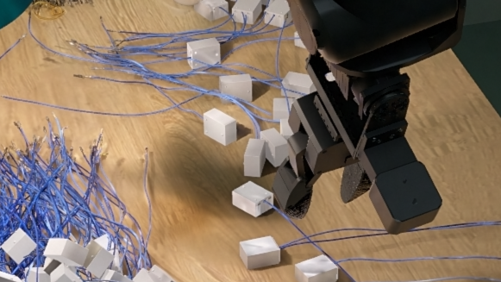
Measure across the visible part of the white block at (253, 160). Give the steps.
True size ≈ 4.0 cm
Endpoints: (252, 176), (256, 138)
Size in pixels = sqrt((256 - 252)^2 + (176 - 138)^2) = 38 px
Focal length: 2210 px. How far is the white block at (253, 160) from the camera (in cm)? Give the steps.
Depth = focal length * true size / size in pixels = 2210 * 4.0 / 38 = 232.6 cm
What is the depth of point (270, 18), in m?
2.469
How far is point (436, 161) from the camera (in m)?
2.257
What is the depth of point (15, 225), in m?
2.105
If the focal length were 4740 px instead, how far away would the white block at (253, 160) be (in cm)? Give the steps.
Depth = focal length * true size / size in pixels = 4740 * 4.0 / 38 = 498.9 cm
